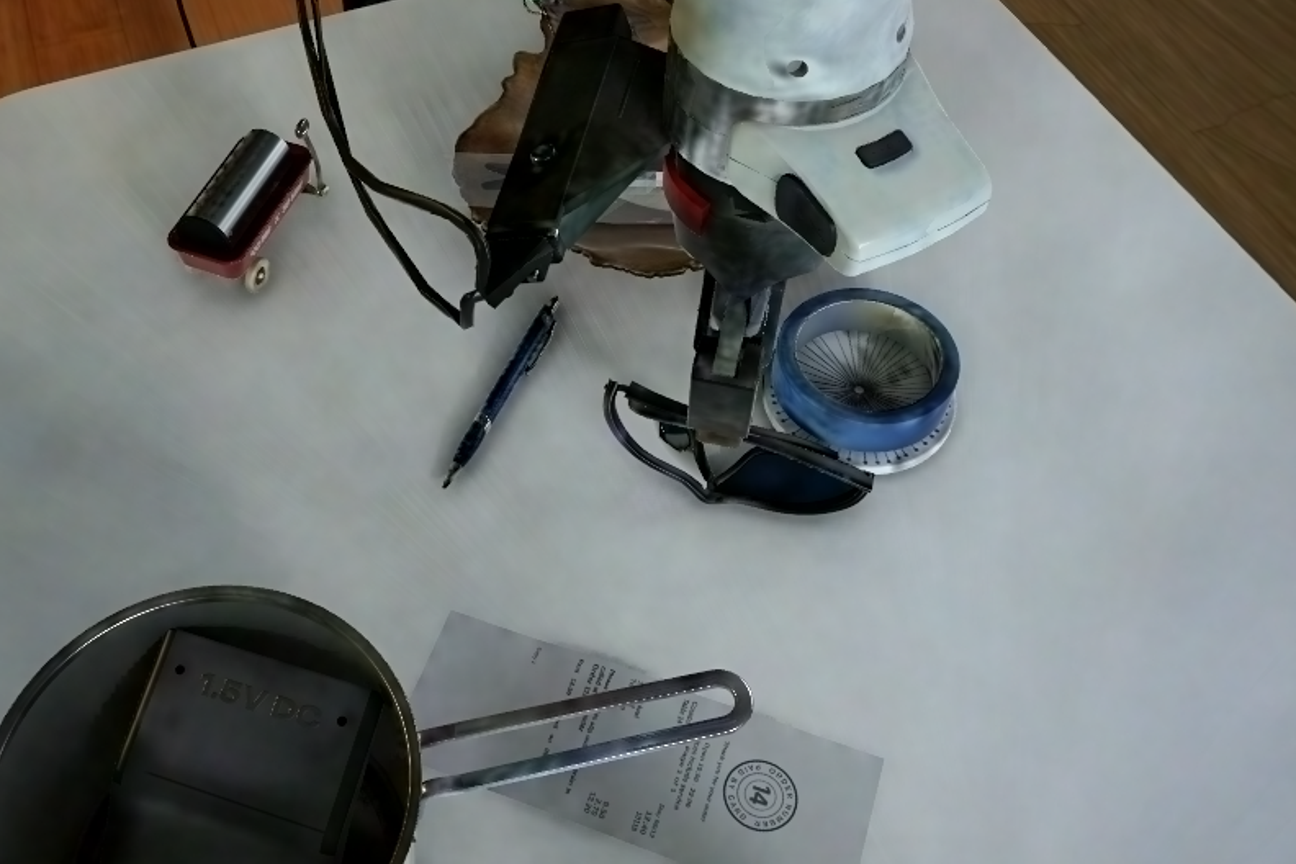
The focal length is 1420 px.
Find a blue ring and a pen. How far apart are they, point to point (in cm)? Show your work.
Blue ring: pixel (941, 352), depth ~ 75.5 cm
Pen: pixel (496, 398), depth ~ 77.7 cm
Gap in the image plane ~ 23.8 cm
Depth gap = 77.7 - 75.5 = 2.2 cm
Distance = sqrt(gap in the image plane**2 + depth gap**2) = sqrt(23.8**2 + 2.2**2) = 23.9 cm
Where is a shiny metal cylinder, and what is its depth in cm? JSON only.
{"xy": [234, 202], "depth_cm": 82.1}
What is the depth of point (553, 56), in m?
0.596
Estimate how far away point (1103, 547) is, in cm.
71.5
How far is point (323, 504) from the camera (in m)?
0.750
